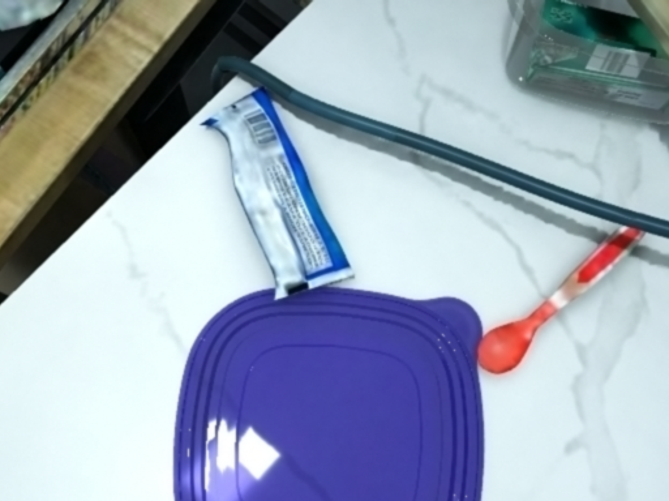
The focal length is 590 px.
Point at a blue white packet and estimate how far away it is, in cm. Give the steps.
Location: (317, 260)
Opposite edges: (244, 211), (308, 180)
Apparent size = √((308 - 244)² + (211 - 180)²) = 71 px
Physical size ≈ 4.4 cm
Depth = focal length · physical size / apparent size = 590 · 4.4 / 71 = 36.6 cm
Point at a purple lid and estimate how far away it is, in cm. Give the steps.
Location: (371, 491)
Opposite edges: (173, 446), (483, 446)
Apparent size = 483 - 173 = 310 px
Physical size ≈ 17.0 cm
Depth = focal length · physical size / apparent size = 590 · 17.0 / 310 = 32.4 cm
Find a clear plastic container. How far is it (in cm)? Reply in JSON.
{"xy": [591, 78], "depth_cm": 34.8}
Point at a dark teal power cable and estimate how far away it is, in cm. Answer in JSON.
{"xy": [506, 175], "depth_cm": 32.3}
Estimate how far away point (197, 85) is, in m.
1.407
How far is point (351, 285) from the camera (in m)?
0.355
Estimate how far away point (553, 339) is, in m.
0.348
